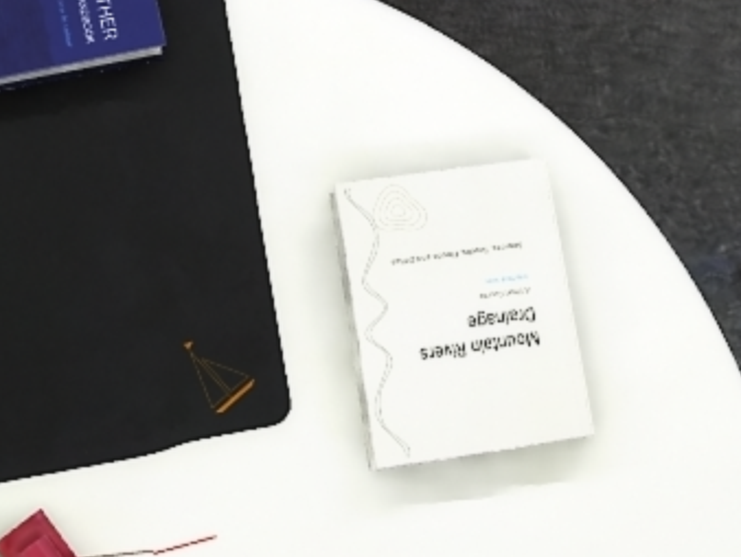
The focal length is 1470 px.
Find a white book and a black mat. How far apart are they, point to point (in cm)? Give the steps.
White book: pixel (485, 376), depth ≈ 120.2 cm
Black mat: pixel (73, 216), depth ≈ 122.4 cm
Difference in the image plane ≈ 36.6 cm
Depth difference = 122.4 − 120.2 = 2.2 cm
Straight-line distance = √(difference in the image plane² + depth difference²) = √(36.6² + 2.2²) = 36.7 cm
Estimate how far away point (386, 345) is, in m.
1.196
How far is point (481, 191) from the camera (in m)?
1.242
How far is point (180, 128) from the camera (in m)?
1.256
